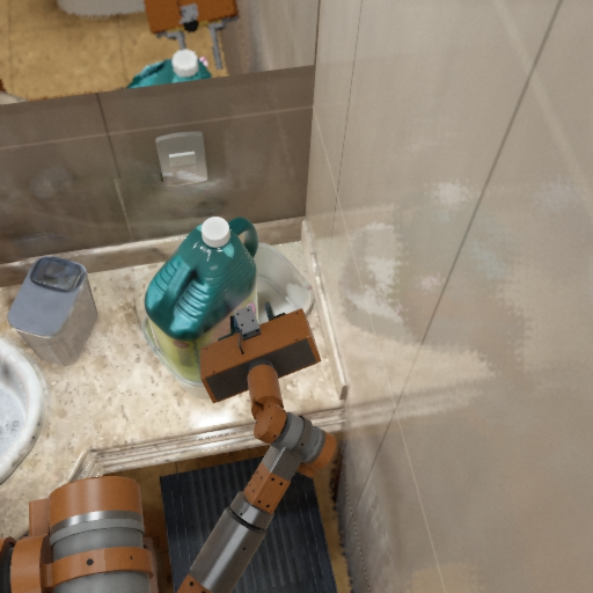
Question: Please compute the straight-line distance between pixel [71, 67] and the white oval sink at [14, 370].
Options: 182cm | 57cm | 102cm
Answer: 57cm

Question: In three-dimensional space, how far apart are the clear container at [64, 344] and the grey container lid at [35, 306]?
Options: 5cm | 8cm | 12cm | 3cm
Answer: 8cm

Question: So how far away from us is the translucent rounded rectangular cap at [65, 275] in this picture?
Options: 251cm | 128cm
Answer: 128cm

